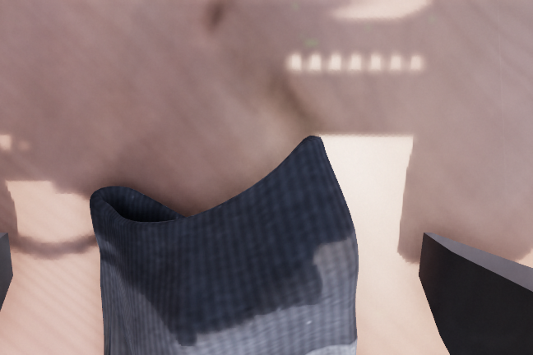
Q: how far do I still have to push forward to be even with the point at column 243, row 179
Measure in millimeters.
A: Approx. 9 millimeters.
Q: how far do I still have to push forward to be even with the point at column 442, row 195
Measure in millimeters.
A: Approx. 8 millimeters.
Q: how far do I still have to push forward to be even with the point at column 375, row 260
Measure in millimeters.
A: Approx. 9 millimeters.
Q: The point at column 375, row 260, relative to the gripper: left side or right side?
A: Right.
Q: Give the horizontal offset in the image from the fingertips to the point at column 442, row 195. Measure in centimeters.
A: 5.1 centimeters right.
